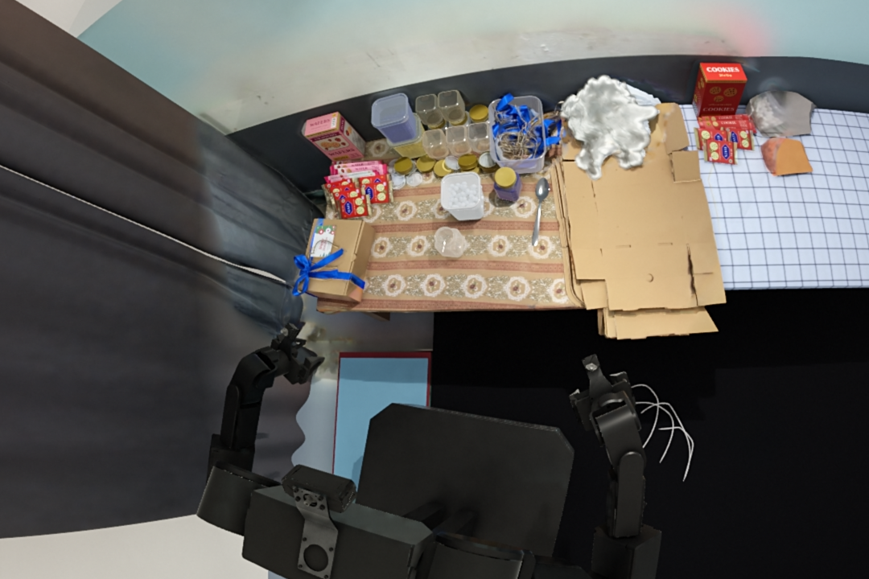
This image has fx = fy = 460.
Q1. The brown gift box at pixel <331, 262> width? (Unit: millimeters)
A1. Something like 205 mm.

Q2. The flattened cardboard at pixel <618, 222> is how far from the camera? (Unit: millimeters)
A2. 1032 mm or so.

